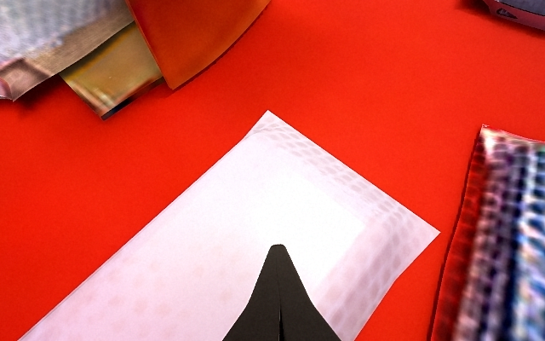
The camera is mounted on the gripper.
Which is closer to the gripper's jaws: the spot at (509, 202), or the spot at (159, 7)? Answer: The spot at (509, 202)
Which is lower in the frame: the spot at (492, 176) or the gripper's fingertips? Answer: The gripper's fingertips
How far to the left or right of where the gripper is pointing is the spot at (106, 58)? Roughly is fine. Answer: Left: 5 in
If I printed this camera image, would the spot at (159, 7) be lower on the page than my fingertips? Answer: No
